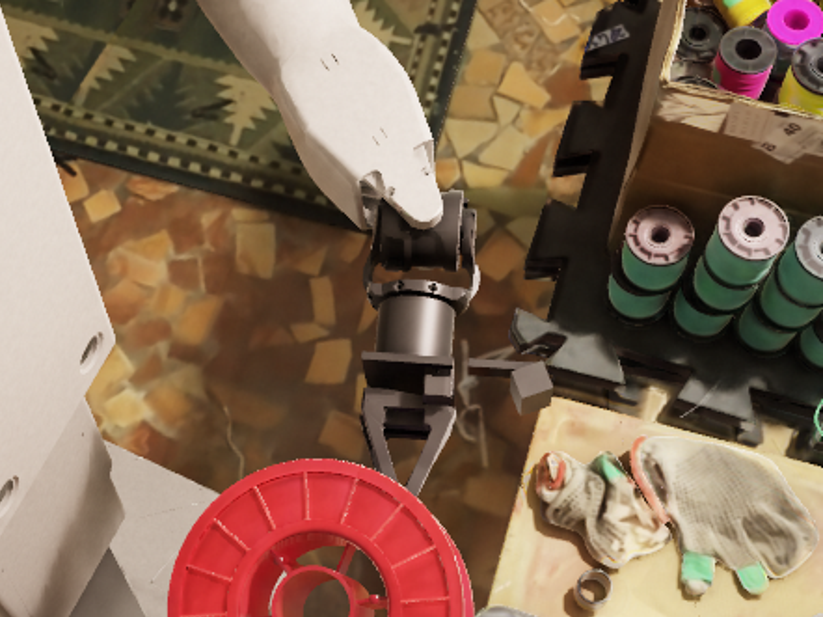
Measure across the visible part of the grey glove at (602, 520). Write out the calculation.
True span ≈ 12.1 cm
Opposite edges: (553, 451), (630, 559)
Span in the image = √((630 - 553)² + (559 - 451)²) = 133 px
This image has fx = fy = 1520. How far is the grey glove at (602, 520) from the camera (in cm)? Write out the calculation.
Depth = focal length · true span / span in the image = 1520 · 12.1 / 133 = 138.3 cm
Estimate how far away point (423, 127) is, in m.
1.125
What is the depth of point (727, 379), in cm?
149.3
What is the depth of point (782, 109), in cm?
125.8
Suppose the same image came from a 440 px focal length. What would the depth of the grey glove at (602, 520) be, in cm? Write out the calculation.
Depth = focal length · true span / span in the image = 440 · 12.1 / 133 = 40.0 cm
